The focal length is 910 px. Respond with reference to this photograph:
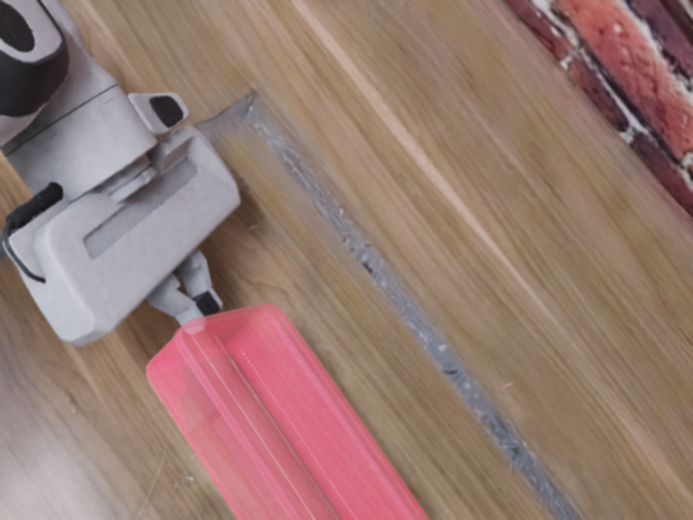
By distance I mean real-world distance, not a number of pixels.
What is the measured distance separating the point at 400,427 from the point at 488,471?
80mm

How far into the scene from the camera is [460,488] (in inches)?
28.79

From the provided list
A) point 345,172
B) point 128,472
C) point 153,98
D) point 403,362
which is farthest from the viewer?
point 345,172

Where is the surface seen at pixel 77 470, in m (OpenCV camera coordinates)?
(-0.207, 0.162, 0.699)

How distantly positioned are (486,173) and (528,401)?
0.685ft

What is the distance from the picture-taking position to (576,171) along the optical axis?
83.9 centimetres

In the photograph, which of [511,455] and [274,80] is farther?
[274,80]

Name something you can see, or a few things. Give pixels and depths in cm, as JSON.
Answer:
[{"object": "pink container", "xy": [264, 408], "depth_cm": 57.7}]

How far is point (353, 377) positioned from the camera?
75.0 centimetres

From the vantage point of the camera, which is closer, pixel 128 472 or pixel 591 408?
pixel 128 472

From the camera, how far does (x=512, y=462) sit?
2.438 ft

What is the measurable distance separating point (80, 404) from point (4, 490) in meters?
0.083

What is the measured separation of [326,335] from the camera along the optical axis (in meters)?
0.759

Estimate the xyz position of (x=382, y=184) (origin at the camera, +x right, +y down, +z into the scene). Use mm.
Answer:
(32, -67, 810)

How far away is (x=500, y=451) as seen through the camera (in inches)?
29.33

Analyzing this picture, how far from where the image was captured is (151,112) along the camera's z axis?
0.621 metres

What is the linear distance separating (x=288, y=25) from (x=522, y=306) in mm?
338

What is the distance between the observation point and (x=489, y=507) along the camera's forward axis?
2.392 feet
